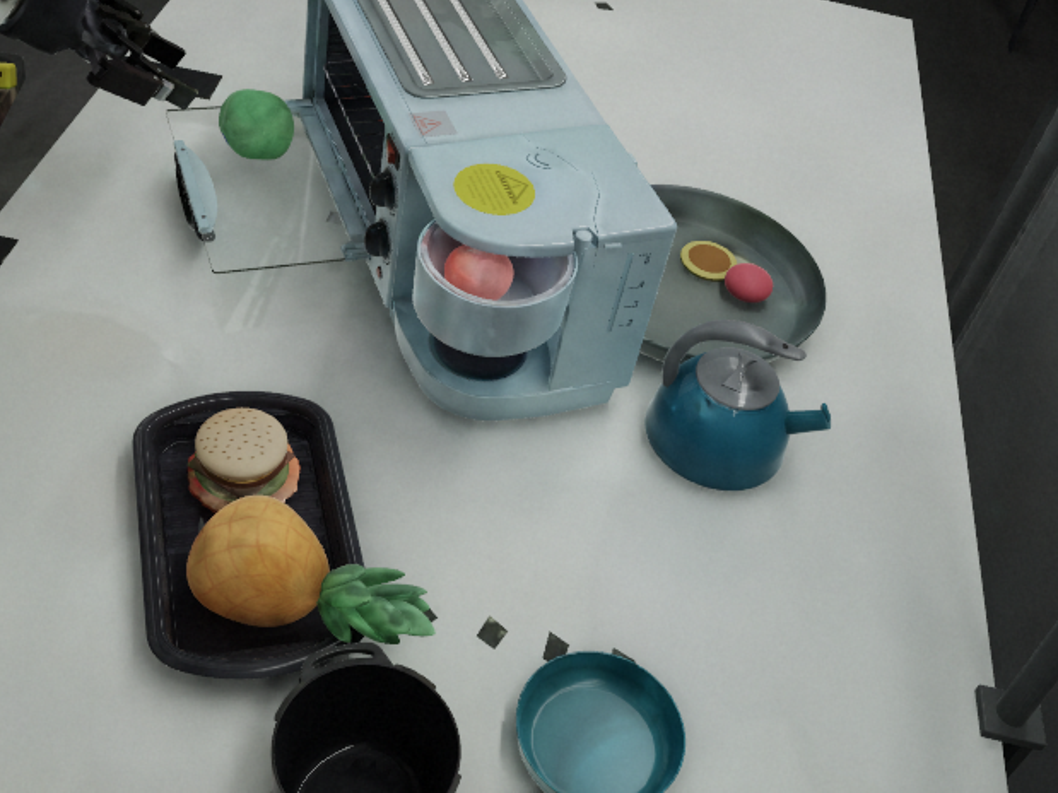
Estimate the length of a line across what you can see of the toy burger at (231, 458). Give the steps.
Real size: about 8.2 cm
Edges: (188, 466), (291, 449)
Size in pixels = sqrt((291 - 188)^2 + (466 - 449)^2) = 104 px
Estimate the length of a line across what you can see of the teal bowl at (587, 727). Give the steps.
Real size: about 11.4 cm
Edges: (516, 722), (683, 722)
Size in pixels = 683 - 516 = 167 px
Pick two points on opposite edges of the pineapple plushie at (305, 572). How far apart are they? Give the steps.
Real size: about 16.2 cm
Edges: (193, 544), (425, 602)
Size in pixels = sqrt((425 - 193)^2 + (602 - 544)^2) = 239 px
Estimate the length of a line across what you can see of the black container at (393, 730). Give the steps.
Real size: about 11.0 cm
Edges: (273, 717), (454, 717)
Size in pixels = 454 - 273 = 181 px
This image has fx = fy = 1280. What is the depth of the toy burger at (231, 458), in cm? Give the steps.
Distance from the camera = focal length * real size / size in pixels = 1280 * 8.2 / 104 = 100.9 cm
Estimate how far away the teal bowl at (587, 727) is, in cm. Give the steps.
Distance from the camera = focal length * real size / size in pixels = 1280 * 11.4 / 167 = 87.4 cm
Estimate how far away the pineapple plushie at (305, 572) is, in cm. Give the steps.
Distance from the camera = focal length * real size / size in pixels = 1280 * 16.2 / 239 = 86.8 cm
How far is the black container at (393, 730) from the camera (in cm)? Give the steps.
Distance from the camera = focal length * real size / size in pixels = 1280 * 11.0 / 181 = 77.8 cm
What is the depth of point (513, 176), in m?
0.998
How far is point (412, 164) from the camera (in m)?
1.001
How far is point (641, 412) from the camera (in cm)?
112.0
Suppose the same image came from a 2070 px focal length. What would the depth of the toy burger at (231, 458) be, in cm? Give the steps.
Distance from the camera = focal length * real size / size in pixels = 2070 * 8.2 / 104 = 163.2 cm
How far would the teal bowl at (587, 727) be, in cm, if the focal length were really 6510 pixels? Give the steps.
Distance from the camera = focal length * real size / size in pixels = 6510 * 11.4 / 167 = 444.4 cm
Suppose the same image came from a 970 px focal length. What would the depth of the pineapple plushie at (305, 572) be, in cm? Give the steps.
Distance from the camera = focal length * real size / size in pixels = 970 * 16.2 / 239 = 65.7 cm
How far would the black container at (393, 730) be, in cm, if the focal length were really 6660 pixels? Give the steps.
Distance from the camera = focal length * real size / size in pixels = 6660 * 11.0 / 181 = 404.8 cm
